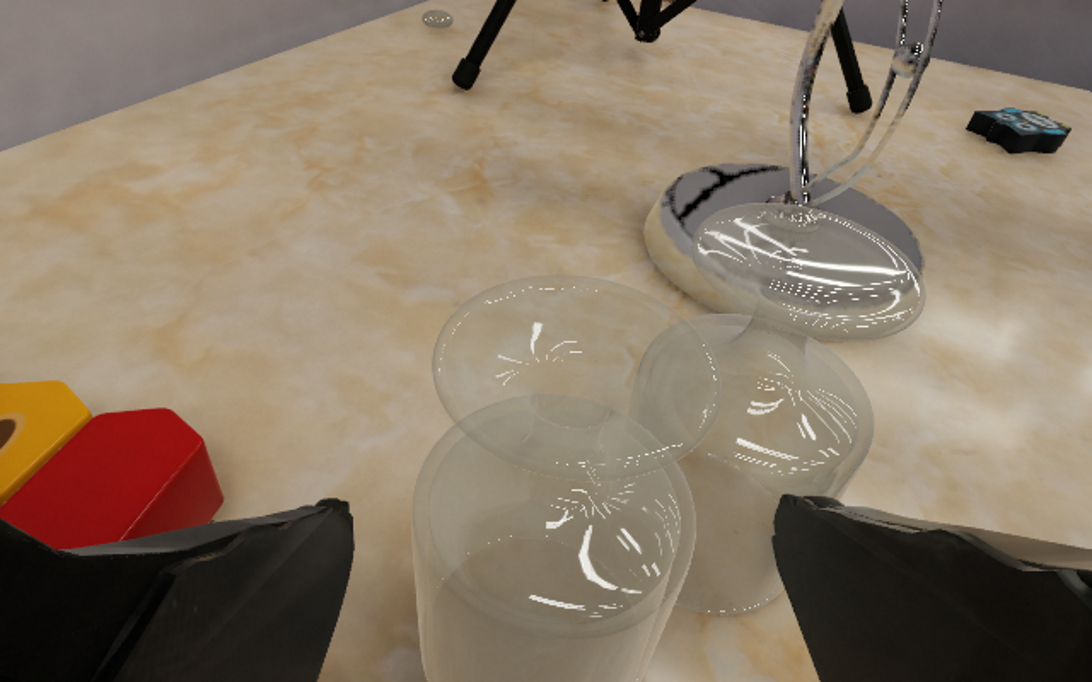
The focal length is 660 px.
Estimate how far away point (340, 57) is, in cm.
56.3
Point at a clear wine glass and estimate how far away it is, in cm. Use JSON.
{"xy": [575, 471], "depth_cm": 10.8}
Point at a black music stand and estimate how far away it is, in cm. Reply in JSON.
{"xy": [843, 52], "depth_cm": 54.2}
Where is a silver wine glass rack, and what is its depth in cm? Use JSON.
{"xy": [908, 58], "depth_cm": 27.0}
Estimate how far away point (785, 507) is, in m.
0.13
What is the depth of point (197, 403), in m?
0.26
